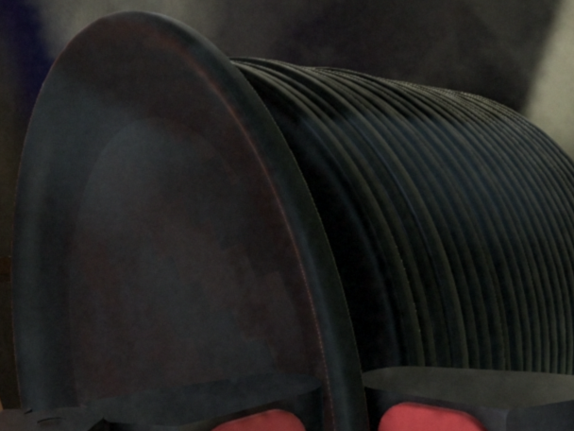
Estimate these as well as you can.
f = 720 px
Prompt: Tell me how much more distant the spot at [563, 11] is than the spot at [80, 215].
Response: 0.068 m

Prompt: Depth check: which is nearer the camera, the black ridged cylinder seen at [394, 199] or the spot at [417, 116]?
Response: The black ridged cylinder seen at [394, 199]

Prompt: please estimate depth for the spot at [315, 161]
Response: 0.265 m

